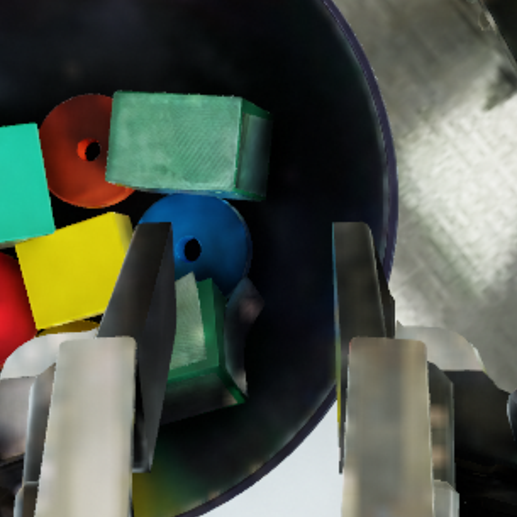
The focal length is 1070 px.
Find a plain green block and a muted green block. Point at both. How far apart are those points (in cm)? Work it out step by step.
Plain green block: pixel (4, 183), depth ≈ 31.1 cm
Muted green block: pixel (238, 131), depth ≈ 29.1 cm
Gap across the image ≈ 7.0 cm
Depth gap = 31.1 - 29.1 = 2.0 cm
Total distance = √(gap across the image² + depth gap²) = √(7.0² + 2.0²) = 7.3 cm
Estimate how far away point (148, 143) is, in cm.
29.9
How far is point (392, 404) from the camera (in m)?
0.122
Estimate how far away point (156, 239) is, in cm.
17.1
